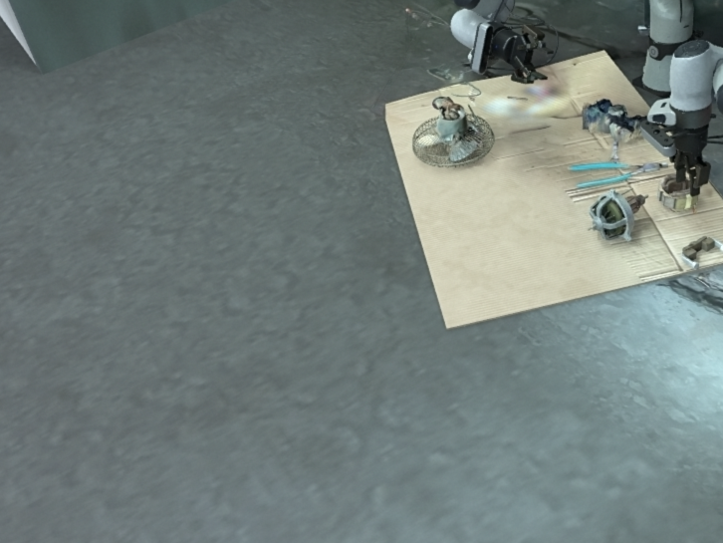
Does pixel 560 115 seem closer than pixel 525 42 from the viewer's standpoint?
No

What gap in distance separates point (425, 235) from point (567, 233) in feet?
1.133

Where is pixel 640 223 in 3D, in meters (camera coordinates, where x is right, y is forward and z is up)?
(0.668, 2.176, 0.115)

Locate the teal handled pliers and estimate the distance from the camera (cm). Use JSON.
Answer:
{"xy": [640, 167], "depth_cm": 233.5}

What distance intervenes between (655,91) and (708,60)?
68.7cm

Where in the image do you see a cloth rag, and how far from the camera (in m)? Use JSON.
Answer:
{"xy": [612, 123], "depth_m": 2.441}

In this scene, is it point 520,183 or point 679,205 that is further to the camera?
point 520,183

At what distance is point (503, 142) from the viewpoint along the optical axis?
8.351 feet

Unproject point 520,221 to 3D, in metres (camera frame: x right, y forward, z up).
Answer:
(0.396, 2.261, 0.124)

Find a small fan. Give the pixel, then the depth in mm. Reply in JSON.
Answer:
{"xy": [455, 132], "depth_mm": 2453}

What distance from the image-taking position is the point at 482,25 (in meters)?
2.203

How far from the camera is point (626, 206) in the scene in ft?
6.848

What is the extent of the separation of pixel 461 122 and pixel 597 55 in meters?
0.674

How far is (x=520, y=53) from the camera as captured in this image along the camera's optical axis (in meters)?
2.214

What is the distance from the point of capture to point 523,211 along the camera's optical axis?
2.290m

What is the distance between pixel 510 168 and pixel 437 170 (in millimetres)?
197

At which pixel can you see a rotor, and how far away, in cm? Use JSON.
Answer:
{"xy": [616, 208], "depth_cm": 209.0}

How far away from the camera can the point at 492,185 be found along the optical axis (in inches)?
94.39

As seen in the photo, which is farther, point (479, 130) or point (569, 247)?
point (479, 130)

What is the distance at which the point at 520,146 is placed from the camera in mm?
2516

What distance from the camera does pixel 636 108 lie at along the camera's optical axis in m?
2.565
